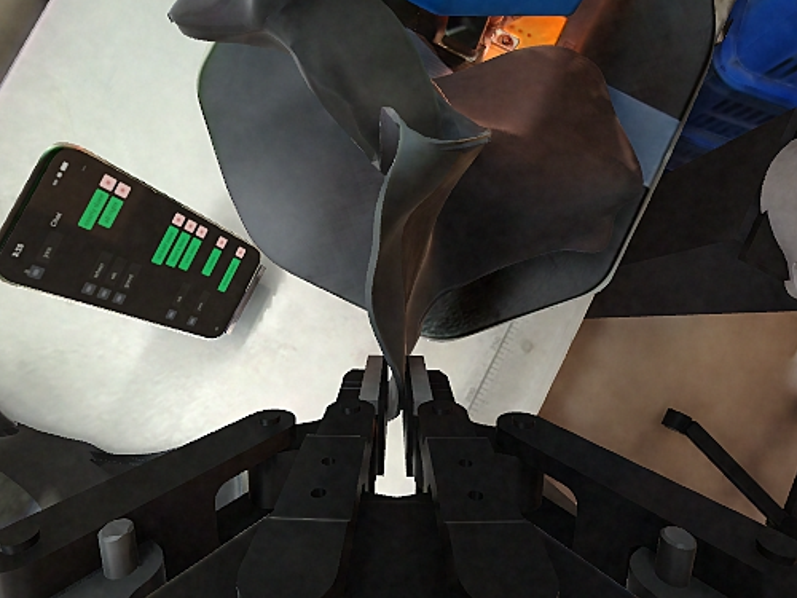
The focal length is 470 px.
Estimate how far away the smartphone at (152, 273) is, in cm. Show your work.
Physical size ≈ 15.5 cm
Edge pixels: (16, 200), (232, 316)
Size in the image = √((232 - 16)² + (316 - 200)²) = 245 px
Distance from the camera = focal length × physical size / size in the image = 470 × 15.5 / 245 = 29.7 cm
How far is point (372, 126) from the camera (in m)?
0.108
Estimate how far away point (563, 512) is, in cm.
10.8
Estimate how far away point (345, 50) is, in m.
0.115
